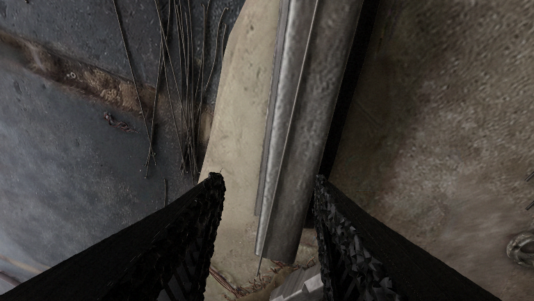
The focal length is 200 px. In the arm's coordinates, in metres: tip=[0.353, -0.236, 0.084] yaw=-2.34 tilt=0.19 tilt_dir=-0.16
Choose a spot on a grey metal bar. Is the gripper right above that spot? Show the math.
Grey metal bar: at (318, 113)
Going straight down, the gripper lands at: (275, 155)
Gap right in the picture ~ 0.023 m
Gap up in the picture ~ 0.029 m
Picture right, in the arm's axes = (cos(yaw), sin(yaw)) = (cos(-2.34), sin(-2.34)) = (-0.696, -0.718)
Picture up, in the arm's axes = (-sin(yaw), cos(yaw)) = (0.718, -0.696)
Move = gap right * picture right + gap up * picture up = 0.023 * (-0.696, -0.718) + 0.029 * (0.718, -0.696) = (0.005, -0.037) m
Target = tip + move = (0.353, -0.236) + (0.005, -0.037) = (0.358, -0.273) m
Length of the move = sqrt(0.005**2 + (-0.037)**2) = 0.037 m
Lined up (within 0.02 m)? 0.037 >= 0.02, so no
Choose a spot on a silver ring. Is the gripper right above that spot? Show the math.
Silver ring: at (511, 246)
Going straight down, the gripper lands at: (275, 155)
Gap right in the picture ~ 0.207 m
Gap up in the picture ~ -0.088 m
Picture right, in the arm's axes = (cos(yaw), sin(yaw)) = (cos(-2.34), sin(-2.34)) = (-0.696, -0.718)
Picture up, in the arm's axes = (-sin(yaw), cos(yaw)) = (0.718, -0.696)
Move = gap right * picture right + gap up * picture up = 0.207 * (-0.696, -0.718) + (-0.088) * (0.718, -0.696) = (-0.207, -0.087) m
Target = tip + move = (0.353, -0.236) + (-0.207, -0.087) = (0.146, -0.323) m
Length of the move = sqrt((-0.207)**2 + (-0.087)**2) = 0.225 m
Lined up (within 0.02 m)? 0.225 >= 0.02, so no
